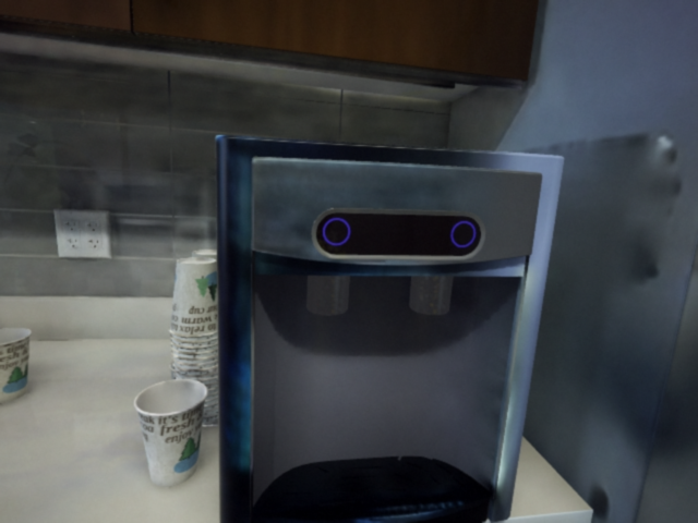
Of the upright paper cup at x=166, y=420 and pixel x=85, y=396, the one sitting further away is pixel x=85, y=396.
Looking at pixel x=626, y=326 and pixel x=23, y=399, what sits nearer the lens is pixel x=626, y=326.
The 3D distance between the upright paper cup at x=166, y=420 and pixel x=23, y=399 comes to 41.2 cm.
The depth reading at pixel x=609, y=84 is 49.4 cm.
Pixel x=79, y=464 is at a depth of 52.0 cm.
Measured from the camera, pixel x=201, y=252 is 72.0 cm away.
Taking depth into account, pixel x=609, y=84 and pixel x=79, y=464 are 89.6 cm apart.
